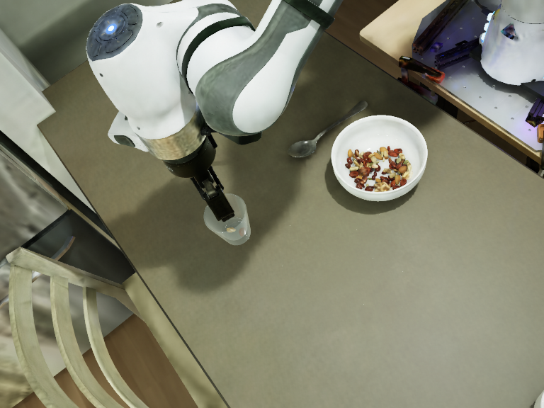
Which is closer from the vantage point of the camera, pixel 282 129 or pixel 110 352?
pixel 282 129

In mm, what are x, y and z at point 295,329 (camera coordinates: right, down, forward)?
(38, 205, 787)

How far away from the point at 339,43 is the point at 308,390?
28.69 inches

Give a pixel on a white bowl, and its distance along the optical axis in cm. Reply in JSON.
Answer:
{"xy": [375, 132], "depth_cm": 89.7}

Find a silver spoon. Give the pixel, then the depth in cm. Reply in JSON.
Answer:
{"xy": [305, 146], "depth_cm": 95.2}

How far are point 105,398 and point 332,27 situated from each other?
2.035 metres

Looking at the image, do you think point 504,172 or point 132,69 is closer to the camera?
point 132,69

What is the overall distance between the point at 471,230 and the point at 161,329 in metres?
0.745

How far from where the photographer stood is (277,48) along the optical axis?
1.514ft

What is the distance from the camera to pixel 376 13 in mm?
2380

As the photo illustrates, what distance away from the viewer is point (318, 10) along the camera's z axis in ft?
1.492

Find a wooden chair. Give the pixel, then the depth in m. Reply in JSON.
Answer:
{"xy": [130, 289], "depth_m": 1.238}

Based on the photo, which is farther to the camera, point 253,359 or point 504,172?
point 504,172

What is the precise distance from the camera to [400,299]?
774 millimetres

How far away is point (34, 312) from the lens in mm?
1476

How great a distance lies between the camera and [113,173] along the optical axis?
1.028 meters

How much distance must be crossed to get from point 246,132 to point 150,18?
149 mm

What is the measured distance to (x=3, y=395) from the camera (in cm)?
166.4

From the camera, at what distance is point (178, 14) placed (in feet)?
1.659

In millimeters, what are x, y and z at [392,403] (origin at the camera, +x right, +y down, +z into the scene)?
(176, 292, 705)
